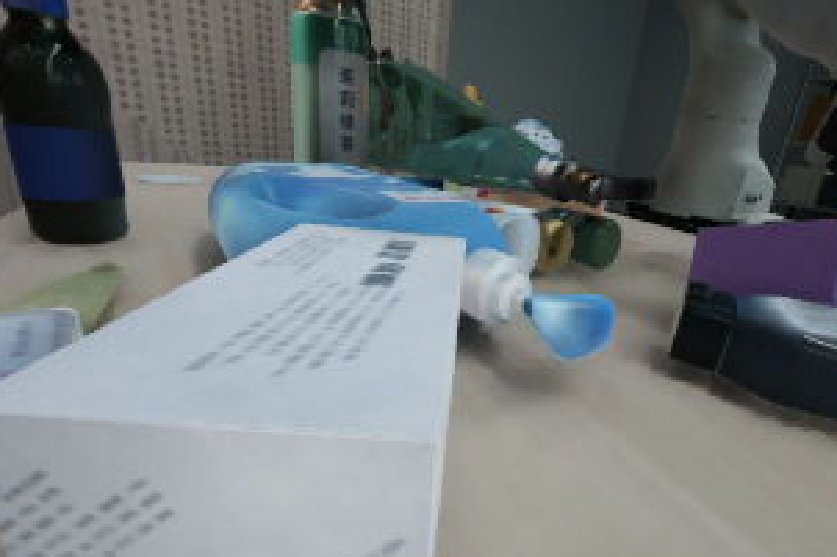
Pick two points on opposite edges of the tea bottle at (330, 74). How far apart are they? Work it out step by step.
Actual size ≈ 6.0 cm
Opposite edges: (291, 74), (368, 74)
Size in the image = 368 − 291 = 77 px
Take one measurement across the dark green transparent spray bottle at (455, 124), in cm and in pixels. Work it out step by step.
Actual size ≈ 7.8 cm
Opposite edges: (446, 179), (461, 92)
Size in the image = √((461 − 446)² + (179 − 92)²) = 88 px
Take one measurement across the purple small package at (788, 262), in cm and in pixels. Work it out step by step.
Actual size ≈ 3.6 cm
Opposite edges: (784, 296), (794, 222)
Size in the image = √((794 − 784)² + (296 − 222)²) = 75 px
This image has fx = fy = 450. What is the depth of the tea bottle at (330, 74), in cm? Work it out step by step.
Depth = focal length × actual size ÷ size in the image = 450 × 6.0 ÷ 77 = 35.1 cm
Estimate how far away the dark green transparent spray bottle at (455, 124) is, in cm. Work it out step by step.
Depth = focal length × actual size ÷ size in the image = 450 × 7.8 ÷ 88 = 39.9 cm
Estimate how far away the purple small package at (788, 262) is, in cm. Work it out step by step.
Depth = focal length × actual size ÷ size in the image = 450 × 3.6 ÷ 75 = 21.6 cm
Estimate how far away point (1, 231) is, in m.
0.316
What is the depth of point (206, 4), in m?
0.840
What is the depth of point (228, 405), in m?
0.063
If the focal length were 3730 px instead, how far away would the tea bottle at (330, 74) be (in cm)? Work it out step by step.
Depth = focal length × actual size ÷ size in the image = 3730 × 6.0 ÷ 77 = 290.6 cm
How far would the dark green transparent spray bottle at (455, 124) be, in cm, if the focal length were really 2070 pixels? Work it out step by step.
Depth = focal length × actual size ÷ size in the image = 2070 × 7.8 ÷ 88 = 183.5 cm
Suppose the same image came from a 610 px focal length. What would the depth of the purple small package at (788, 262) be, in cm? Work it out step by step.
Depth = focal length × actual size ÷ size in the image = 610 × 3.6 ÷ 75 = 29.3 cm
